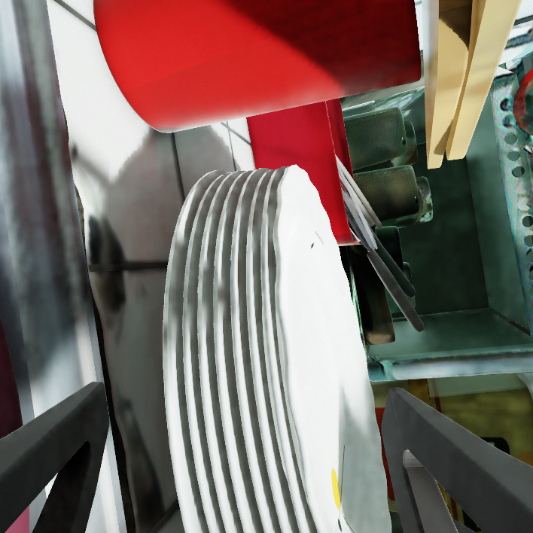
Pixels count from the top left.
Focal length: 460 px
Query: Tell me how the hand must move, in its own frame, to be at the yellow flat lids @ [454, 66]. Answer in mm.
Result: 53 right, 76 up and 45 forward
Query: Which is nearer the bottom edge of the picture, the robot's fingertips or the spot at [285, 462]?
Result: the spot at [285, 462]
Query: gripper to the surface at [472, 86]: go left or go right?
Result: right
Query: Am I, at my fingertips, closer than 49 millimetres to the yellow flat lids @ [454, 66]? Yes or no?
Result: no
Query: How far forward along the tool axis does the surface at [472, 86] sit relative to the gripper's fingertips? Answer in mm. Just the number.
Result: 59
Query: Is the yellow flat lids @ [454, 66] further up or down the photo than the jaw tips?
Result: up
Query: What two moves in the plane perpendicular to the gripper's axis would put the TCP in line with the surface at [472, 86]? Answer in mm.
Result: 65 right and 70 up
